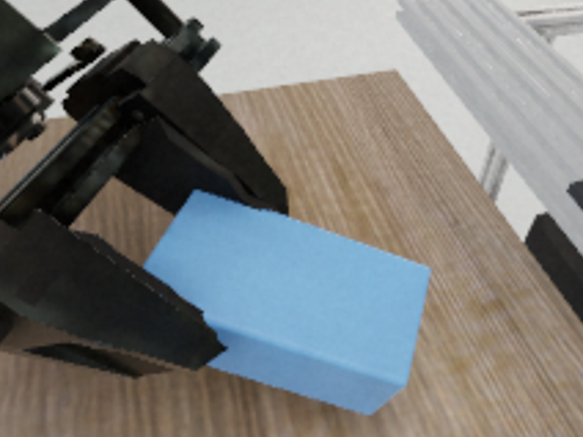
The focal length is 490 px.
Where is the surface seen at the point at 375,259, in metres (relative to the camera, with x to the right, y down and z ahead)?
(0.022, 0.010, 0.126)

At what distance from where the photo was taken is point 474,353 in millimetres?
160

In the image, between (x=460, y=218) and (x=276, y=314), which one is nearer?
(x=276, y=314)

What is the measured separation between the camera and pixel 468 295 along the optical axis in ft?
0.566

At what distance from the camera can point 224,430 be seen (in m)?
0.155

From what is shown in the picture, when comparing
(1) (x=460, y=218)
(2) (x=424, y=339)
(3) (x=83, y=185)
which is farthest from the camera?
(1) (x=460, y=218)

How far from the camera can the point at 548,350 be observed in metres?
0.158

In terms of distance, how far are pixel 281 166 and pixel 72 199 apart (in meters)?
0.114

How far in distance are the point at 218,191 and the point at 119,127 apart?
2.5 cm

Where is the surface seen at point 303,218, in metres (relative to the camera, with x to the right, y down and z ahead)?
(0.007, -0.001, 0.199)

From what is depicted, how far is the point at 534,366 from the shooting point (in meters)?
0.155

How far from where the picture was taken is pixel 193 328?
11.5 centimetres

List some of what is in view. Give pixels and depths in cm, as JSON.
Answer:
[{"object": "blue block", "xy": [331, 309], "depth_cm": 11.9}]

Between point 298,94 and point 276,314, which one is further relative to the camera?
point 298,94

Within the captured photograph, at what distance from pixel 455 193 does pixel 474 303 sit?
2.02 inches

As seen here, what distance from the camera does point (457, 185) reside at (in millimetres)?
205

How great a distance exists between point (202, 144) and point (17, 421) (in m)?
0.091

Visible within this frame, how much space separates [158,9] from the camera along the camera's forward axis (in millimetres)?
130
